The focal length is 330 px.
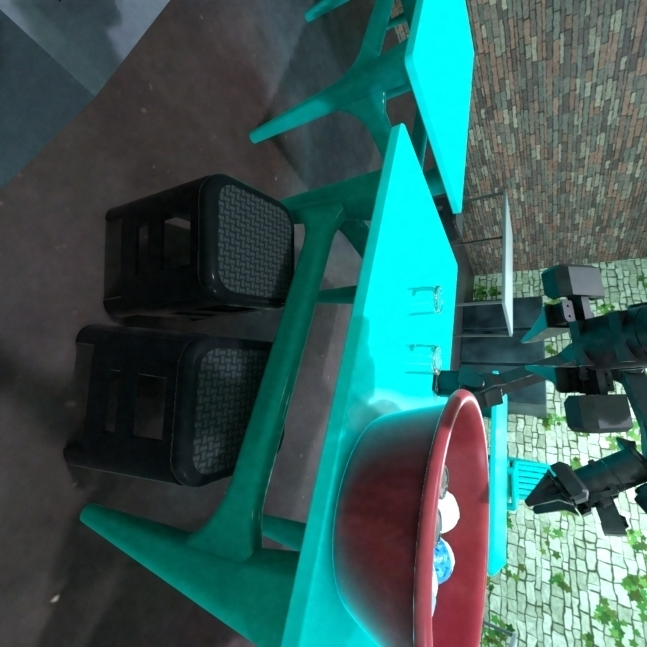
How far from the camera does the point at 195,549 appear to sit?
569mm

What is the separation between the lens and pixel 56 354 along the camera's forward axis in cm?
75.3

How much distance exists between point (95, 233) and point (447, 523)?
1.03 m

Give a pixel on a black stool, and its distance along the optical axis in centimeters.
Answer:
(206, 392), 60.4 centimeters

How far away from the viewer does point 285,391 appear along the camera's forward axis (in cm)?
64.0

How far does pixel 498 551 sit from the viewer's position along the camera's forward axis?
1816mm

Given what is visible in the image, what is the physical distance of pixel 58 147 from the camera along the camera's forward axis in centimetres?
76.9

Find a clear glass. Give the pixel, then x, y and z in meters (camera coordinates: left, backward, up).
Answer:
(412, 358), at (-0.183, -0.672, -0.072)

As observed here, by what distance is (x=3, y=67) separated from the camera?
0.23 metres

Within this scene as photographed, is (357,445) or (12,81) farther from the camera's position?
(357,445)

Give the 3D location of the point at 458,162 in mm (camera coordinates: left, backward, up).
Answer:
(-528, -1273, 629)

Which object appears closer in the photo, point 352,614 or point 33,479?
point 352,614

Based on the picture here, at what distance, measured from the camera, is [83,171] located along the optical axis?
2.656 feet

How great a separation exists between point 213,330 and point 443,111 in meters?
1.07

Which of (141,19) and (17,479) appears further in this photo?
(17,479)

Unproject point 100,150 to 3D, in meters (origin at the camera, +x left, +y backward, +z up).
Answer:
(0.579, -0.843, 0.450)

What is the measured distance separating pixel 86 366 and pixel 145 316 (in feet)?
0.62

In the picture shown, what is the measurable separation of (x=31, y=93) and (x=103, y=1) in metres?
0.09

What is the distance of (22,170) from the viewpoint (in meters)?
0.71
